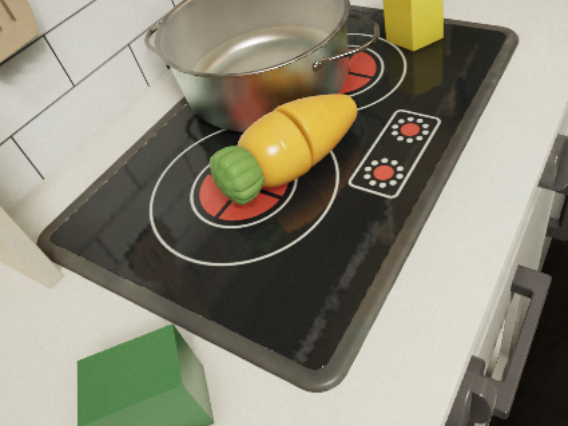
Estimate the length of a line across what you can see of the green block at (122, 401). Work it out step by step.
True size ≈ 5.1 cm
Edge pixels: (77, 420), (204, 369)
Apparent size = sqrt((204 - 77)^2 + (420 - 369)^2) = 137 px
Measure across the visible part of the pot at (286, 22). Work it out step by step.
True size ≈ 10.9 cm
Edge pixels: (176, 78), (349, 9)
Apparent size = sqrt((349 - 176)^2 + (78 - 9)^2) = 186 px
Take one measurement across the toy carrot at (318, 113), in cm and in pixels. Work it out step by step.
True size ≈ 3.0 cm
Edge pixels: (307, 97), (339, 142)
Apparent size = sqrt((339 - 307)^2 + (142 - 97)^2) = 55 px
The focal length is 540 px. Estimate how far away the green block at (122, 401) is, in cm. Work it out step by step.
Distance = focal length * true size / apparent size = 540 * 5.1 / 137 = 20.1 cm
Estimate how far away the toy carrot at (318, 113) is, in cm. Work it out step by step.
Distance = focal length * true size / apparent size = 540 * 3.0 / 55 = 29.5 cm
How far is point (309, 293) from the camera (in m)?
0.25
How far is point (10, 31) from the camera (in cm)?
27.3
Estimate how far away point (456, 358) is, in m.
0.22
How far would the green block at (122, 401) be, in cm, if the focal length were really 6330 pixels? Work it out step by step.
Distance = focal length * true size / apparent size = 6330 * 5.1 / 137 = 235.6 cm
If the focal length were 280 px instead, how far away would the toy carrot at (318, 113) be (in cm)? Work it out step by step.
Distance = focal length * true size / apparent size = 280 * 3.0 / 55 = 15.3 cm
